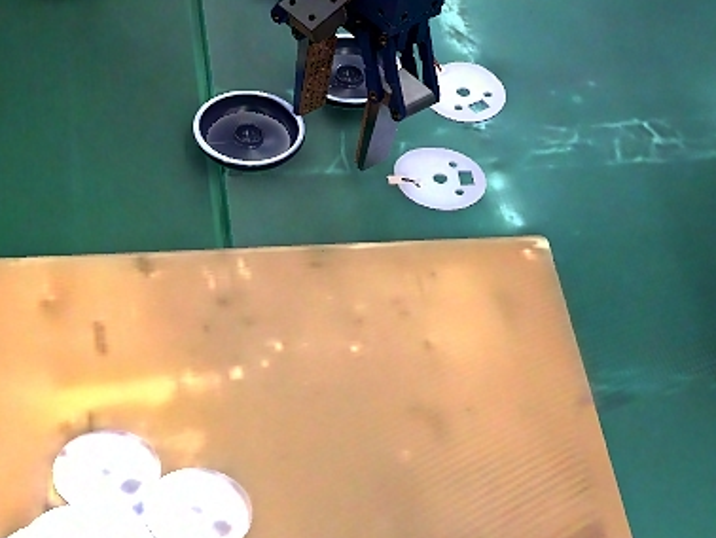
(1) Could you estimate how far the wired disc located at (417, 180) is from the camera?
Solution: ~115.5 cm
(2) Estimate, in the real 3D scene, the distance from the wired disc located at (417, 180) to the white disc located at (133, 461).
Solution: ~24.6 cm
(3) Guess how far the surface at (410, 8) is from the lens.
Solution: ~107.6 cm
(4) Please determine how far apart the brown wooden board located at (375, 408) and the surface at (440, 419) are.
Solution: ~3.5 cm
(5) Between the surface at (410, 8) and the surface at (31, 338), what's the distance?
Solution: ~26.8 cm
